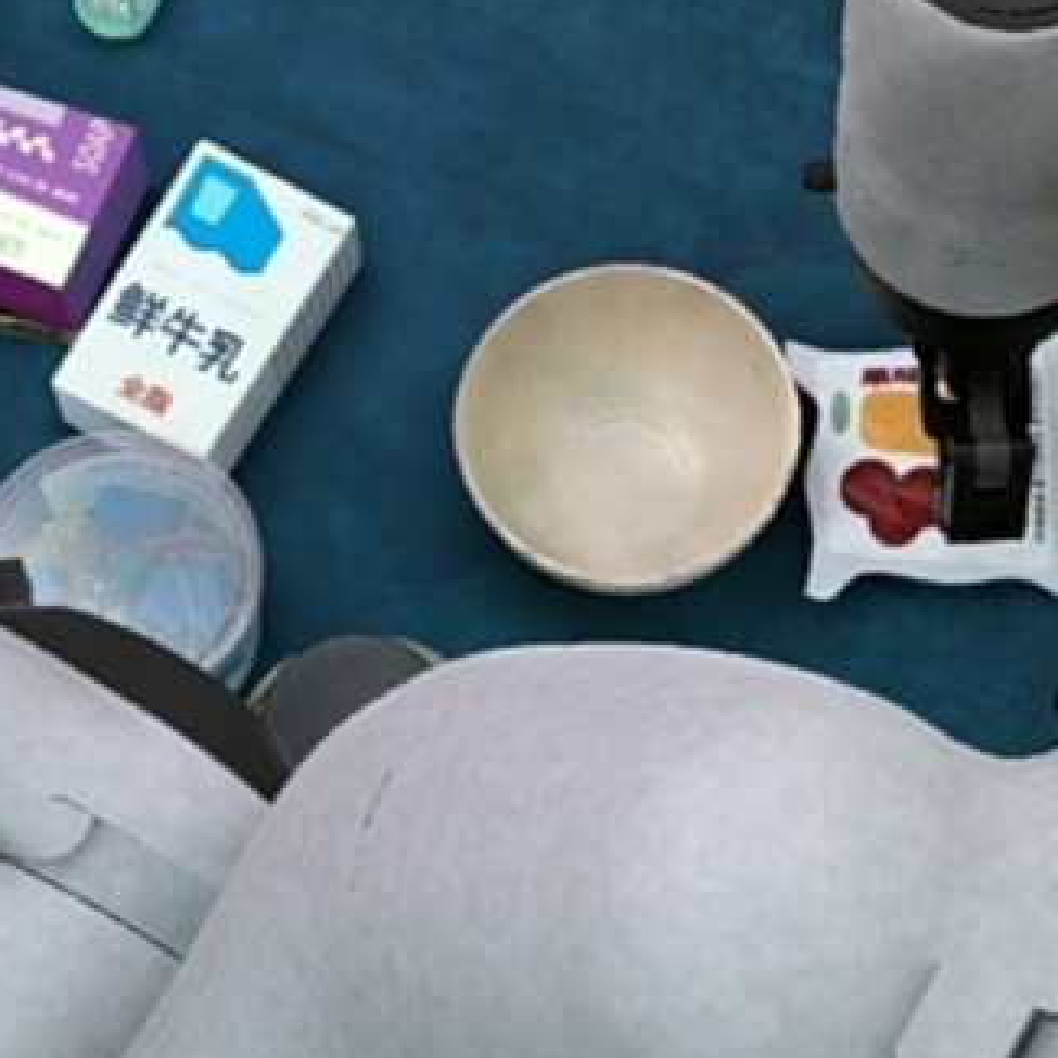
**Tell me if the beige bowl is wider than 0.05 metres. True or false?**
true

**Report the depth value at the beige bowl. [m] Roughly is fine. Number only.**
1.5

